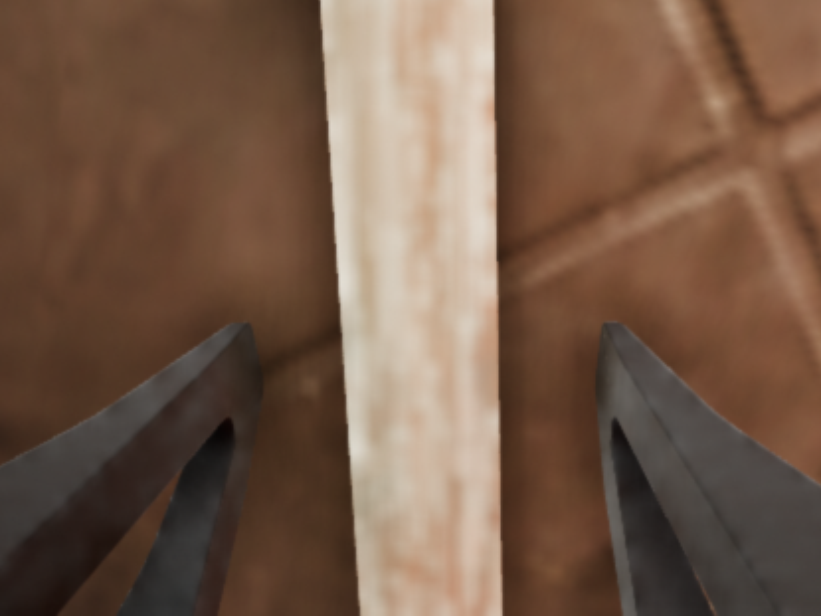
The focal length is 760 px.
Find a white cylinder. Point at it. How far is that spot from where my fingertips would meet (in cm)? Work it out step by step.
Where the fingertips would meet: at (428, 352), depth ≈ 12.1 cm
White cylinder: at (438, 109), depth ≈ 9.2 cm
Ahead = object depth - fingertip depth = 9.2 - 12.1 = -2.9 cm
Right of the fingertips ≈ 0.3 cm
Down from the fingertips ≈ -3.4 cm
Distance = √(ahead² + right² + down²) = √((-2.9)² + 0.3² + (-3.4)²) = 4.5 cm
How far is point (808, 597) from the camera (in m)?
0.056
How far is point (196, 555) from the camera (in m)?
0.100
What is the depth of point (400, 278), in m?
0.098
